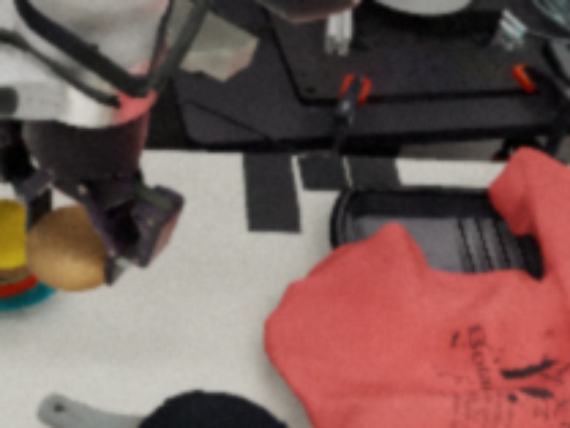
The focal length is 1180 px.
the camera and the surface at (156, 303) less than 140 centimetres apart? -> yes
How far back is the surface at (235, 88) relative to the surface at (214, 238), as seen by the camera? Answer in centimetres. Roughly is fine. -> 20
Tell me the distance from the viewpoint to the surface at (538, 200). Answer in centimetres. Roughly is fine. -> 106
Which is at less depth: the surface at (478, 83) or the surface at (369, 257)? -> surface at (369, 257)
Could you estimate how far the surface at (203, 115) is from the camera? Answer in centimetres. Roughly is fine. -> 121
